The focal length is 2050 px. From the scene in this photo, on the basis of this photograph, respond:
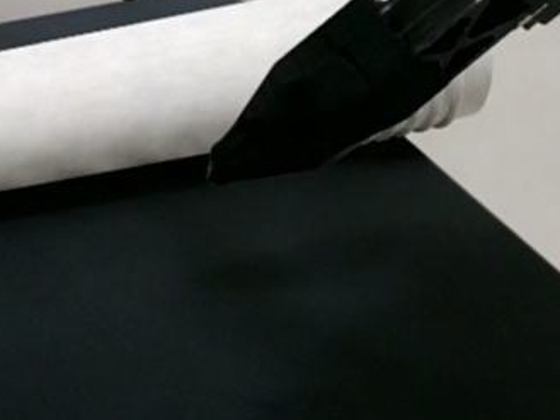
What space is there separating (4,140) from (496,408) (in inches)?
5.95

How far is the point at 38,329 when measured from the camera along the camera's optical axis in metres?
0.518

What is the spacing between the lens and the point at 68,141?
21.80 inches

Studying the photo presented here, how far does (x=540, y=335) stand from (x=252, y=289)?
0.075 metres

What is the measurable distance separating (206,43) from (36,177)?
0.060m

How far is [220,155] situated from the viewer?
43.0cm

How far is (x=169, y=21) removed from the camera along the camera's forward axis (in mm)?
574

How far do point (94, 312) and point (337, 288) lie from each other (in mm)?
64

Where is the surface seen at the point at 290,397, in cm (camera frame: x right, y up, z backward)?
(0.2, -4.5, -49.6)

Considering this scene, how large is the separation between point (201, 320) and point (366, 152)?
0.332 ft

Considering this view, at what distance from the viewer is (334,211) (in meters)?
0.572

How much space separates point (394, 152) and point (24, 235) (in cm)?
11.5

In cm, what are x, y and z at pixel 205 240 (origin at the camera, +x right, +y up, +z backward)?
(-2.0, -0.8, -55.7)

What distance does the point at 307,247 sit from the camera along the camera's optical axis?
1.823 feet

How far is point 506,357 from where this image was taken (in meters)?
0.514

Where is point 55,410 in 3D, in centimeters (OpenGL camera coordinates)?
(-5.4, -4.8, -48.8)

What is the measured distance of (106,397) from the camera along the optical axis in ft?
1.620

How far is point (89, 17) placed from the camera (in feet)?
2.216
